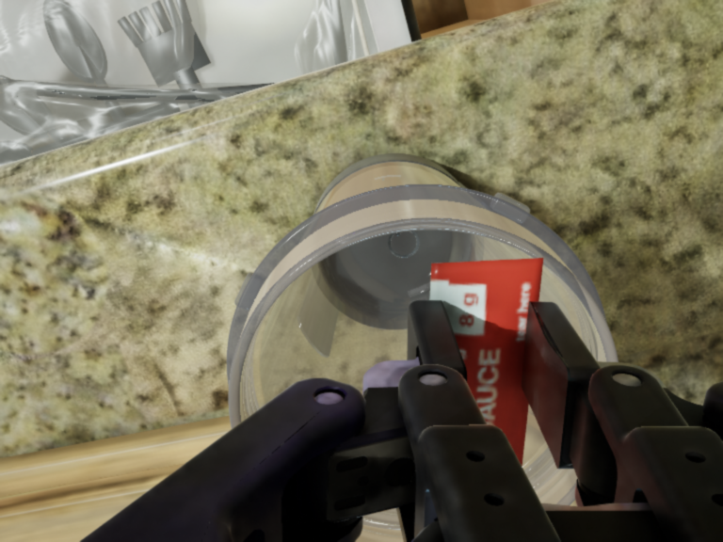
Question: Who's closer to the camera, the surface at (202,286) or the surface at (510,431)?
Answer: It looks like the surface at (510,431) is nearer.

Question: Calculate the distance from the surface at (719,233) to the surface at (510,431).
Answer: About 207 mm.

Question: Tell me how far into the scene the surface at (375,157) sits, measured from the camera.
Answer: It's roughly 308 mm from the lens.

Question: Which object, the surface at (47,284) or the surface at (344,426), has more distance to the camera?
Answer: The surface at (47,284) sits farther back.

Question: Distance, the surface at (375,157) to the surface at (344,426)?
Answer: Looks like 208 mm.

